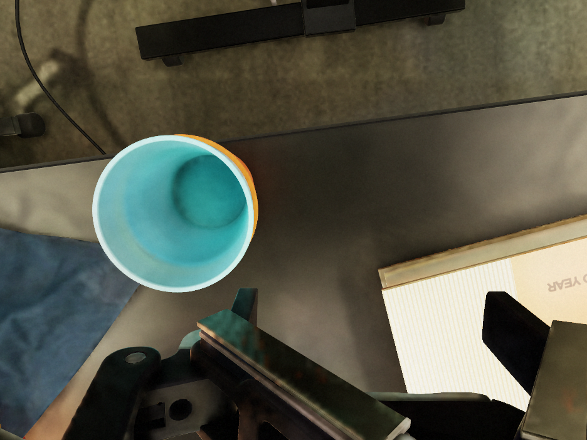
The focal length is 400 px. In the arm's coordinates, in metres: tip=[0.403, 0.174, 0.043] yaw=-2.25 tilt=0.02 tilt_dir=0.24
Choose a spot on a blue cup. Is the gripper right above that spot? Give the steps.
Blue cup: pixel (194, 194)
Going straight down, the gripper lands at: (337, 224)
Error right in the picture ≈ -0.101 m
Error up in the picture ≈ 0.024 m
Picture right, in the arm's axes = (cos(yaw), sin(yaw)) = (cos(-2.25), sin(-2.25)) = (-0.628, -0.778)
Picture up, in the arm's axes = (-sin(yaw), cos(yaw)) = (0.778, -0.628)
Move = error right × picture right + error up × picture up = -0.101 × (-0.628, -0.778) + 0.024 × (0.778, -0.628) = (0.082, 0.064) m
Target = tip + move = (0.403, 0.174) + (0.082, 0.064) = (0.485, 0.238) m
Distance to move = √(0.082² + 0.064²) = 0.104 m
Lined up (within 0.02 m)? 0.104 ≥ 0.02, so no
